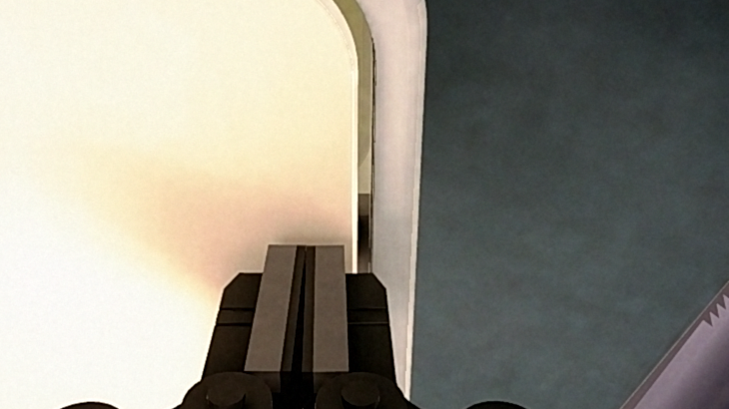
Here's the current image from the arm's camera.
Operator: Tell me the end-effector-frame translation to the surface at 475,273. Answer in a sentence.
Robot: Go 63 millimetres to the right, 113 millimetres down and 182 millimetres forward.
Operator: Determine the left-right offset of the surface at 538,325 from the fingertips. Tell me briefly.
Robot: 93 millimetres to the right, more or less.
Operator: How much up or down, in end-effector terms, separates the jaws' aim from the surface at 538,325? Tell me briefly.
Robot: 140 millimetres down in the wrist view.
